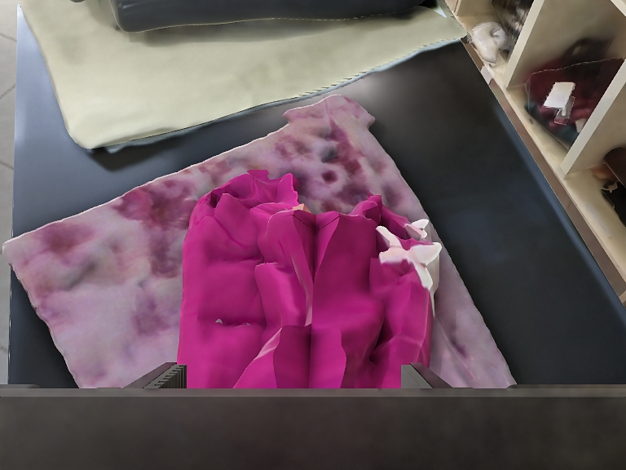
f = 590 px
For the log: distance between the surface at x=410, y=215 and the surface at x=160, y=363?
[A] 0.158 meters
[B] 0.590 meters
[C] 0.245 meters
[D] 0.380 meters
[A]

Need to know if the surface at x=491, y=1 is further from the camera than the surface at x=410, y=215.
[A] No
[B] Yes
[B]

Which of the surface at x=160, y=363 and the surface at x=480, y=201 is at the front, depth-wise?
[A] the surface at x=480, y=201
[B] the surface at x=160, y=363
[B]

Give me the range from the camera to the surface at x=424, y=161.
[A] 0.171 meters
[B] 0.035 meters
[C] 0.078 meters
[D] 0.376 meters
[D]

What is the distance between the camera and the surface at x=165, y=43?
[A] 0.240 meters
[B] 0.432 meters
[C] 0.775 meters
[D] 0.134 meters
[B]

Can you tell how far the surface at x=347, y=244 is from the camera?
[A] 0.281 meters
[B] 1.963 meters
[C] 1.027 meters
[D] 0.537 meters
[A]

